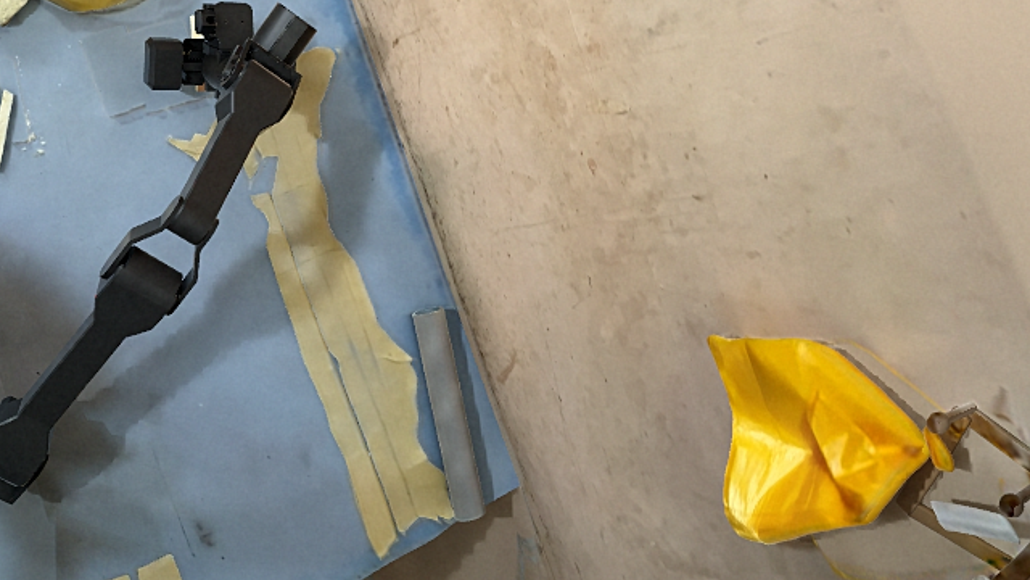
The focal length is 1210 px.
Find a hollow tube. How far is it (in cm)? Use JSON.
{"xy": [470, 508], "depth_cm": 173.0}
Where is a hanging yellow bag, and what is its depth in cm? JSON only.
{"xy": [802, 482], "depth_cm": 116.7}
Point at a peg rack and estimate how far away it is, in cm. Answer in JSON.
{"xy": [1000, 439], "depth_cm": 105.1}
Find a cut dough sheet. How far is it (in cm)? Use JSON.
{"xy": [296, 190], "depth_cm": 167.1}
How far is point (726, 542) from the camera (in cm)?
144.8
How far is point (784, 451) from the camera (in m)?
1.23
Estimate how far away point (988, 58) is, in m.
0.94
